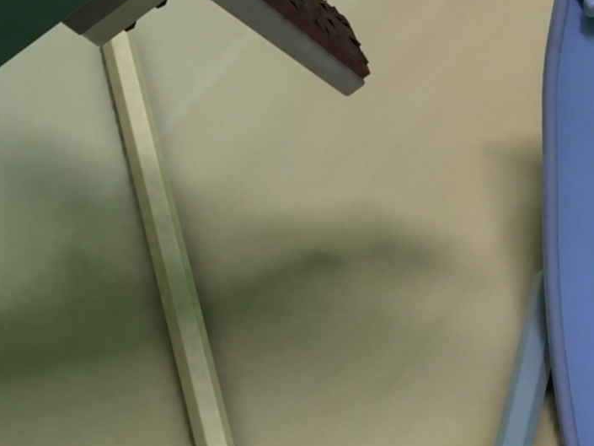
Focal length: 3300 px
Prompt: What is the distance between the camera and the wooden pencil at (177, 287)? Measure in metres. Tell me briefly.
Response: Estimated at 0.733 m.

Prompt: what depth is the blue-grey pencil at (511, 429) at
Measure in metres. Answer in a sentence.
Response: The depth is 0.702 m.

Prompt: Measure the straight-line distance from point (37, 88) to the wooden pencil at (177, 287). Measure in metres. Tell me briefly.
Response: Around 0.082 m, point to point.

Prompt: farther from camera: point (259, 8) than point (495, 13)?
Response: No

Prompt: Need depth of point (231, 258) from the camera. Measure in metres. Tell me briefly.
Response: Estimated at 0.749 m.

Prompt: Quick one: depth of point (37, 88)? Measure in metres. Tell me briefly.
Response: 0.790 m from the camera.

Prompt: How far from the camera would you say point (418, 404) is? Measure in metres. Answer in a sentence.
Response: That's 0.717 m.

